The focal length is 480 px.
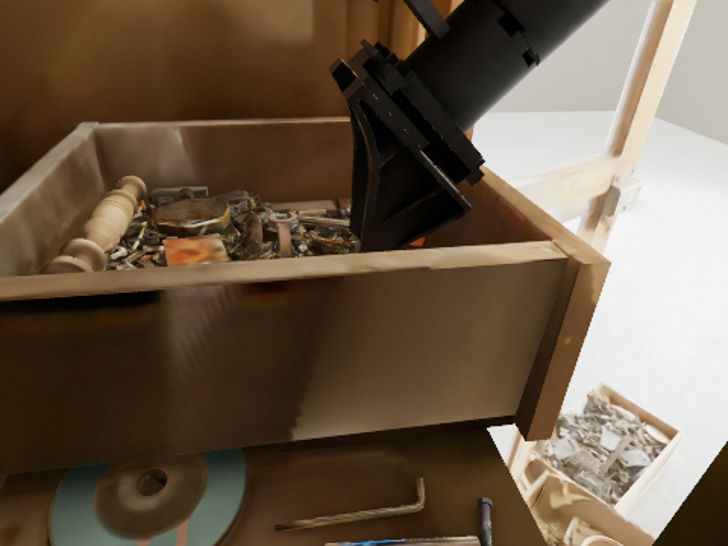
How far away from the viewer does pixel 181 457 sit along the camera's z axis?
264 millimetres

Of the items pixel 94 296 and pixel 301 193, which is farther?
pixel 301 193

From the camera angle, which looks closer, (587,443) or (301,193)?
(301,193)

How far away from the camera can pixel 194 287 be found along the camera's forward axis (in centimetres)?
20.5

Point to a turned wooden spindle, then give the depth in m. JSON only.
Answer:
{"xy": [116, 205], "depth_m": 0.366}

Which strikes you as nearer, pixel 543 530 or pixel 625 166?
pixel 625 166

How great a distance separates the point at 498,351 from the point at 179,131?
1.129ft

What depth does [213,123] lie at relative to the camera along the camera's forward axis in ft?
1.453

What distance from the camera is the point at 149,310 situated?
0.206 metres

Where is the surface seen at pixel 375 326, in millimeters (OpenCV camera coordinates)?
(5, 27, 239)

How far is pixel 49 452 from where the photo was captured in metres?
0.242

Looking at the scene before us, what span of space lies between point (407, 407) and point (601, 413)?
1.738m

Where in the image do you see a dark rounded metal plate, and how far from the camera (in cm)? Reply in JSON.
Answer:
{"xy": [219, 211], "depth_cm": 40.9}

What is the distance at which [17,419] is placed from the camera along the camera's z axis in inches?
8.90

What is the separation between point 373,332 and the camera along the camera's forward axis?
0.790 feet

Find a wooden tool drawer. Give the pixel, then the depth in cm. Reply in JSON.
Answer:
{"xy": [220, 357], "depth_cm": 22.9}

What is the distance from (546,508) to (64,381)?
156.2 centimetres

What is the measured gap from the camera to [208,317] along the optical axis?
0.215 metres

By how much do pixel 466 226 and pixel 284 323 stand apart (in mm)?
182

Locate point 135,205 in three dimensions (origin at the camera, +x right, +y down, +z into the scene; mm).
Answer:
(-193, -57, 396)
